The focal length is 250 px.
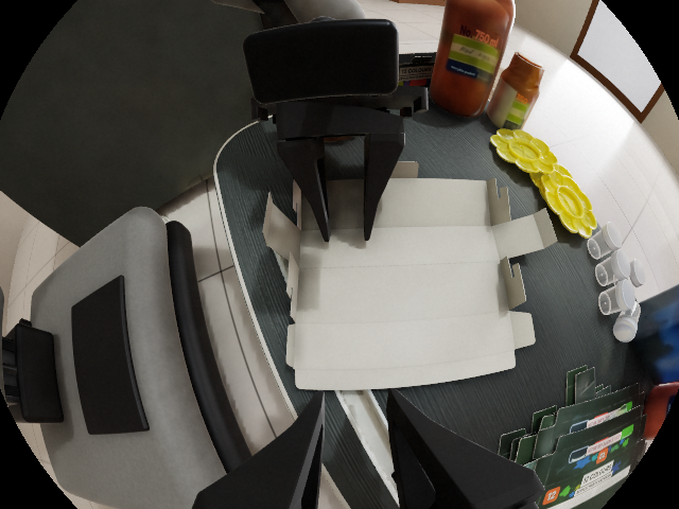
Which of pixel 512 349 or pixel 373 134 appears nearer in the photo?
pixel 373 134

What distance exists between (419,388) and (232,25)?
0.526m

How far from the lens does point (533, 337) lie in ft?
0.465

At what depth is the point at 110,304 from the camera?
22.5 cm

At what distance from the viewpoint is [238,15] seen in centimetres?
24.8

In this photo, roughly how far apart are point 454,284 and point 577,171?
0.842 m

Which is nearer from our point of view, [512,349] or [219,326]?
[512,349]

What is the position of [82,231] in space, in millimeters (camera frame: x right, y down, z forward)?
(-632, -56, 384)

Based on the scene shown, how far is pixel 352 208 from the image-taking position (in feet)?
0.639

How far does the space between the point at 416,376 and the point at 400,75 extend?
31.9 cm

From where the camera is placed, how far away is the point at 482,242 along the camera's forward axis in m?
0.183

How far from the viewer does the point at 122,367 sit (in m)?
0.194

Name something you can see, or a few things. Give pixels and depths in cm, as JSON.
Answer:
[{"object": "small clear pot", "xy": [606, 304], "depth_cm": 14.0}, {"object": "flattened printed box", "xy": [584, 388], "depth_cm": 11.9}, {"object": "yellow flower palette", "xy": [539, 158], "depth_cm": 19.7}, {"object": "large reddish-brown paint bottle", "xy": [479, 53], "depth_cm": 16.6}]

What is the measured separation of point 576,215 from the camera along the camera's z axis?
177 millimetres

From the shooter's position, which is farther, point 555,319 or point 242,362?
point 242,362

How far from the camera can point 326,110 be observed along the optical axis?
0.120 m

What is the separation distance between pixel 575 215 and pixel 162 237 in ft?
1.784

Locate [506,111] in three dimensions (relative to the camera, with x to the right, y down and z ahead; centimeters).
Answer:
(19.5, -16.7, 21.5)
